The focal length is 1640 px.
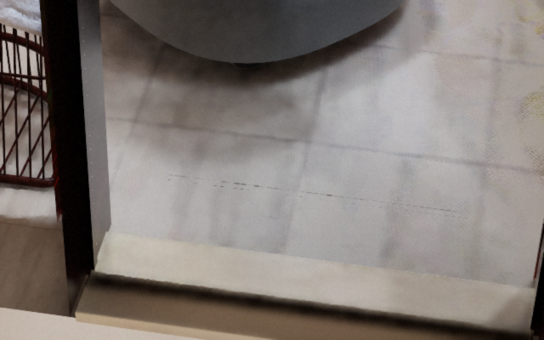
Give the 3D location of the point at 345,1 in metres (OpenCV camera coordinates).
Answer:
(0.128, -0.294, 2.865)

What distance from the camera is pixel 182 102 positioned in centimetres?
287.3

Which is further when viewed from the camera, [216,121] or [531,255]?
[216,121]

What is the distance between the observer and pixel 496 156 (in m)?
2.778

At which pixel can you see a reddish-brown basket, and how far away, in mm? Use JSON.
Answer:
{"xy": [30, 183], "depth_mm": 2679}

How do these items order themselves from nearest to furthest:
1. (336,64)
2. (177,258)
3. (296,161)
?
(177,258)
(296,161)
(336,64)

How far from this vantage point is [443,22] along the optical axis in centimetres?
307.8

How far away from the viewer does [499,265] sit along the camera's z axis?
257.2 centimetres

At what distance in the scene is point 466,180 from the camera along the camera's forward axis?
272.8 cm

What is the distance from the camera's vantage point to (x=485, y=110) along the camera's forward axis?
9.429ft

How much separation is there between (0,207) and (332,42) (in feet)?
2.201

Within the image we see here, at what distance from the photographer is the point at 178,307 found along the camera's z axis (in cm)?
246.9

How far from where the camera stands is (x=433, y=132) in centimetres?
282.5

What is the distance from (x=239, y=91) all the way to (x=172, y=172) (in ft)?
0.817

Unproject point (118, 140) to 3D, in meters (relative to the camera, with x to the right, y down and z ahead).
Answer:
(-0.261, -0.050, 2.788)

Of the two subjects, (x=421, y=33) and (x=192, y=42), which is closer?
(x=192, y=42)

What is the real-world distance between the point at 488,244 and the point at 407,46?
1.781ft

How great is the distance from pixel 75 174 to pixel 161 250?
244 millimetres
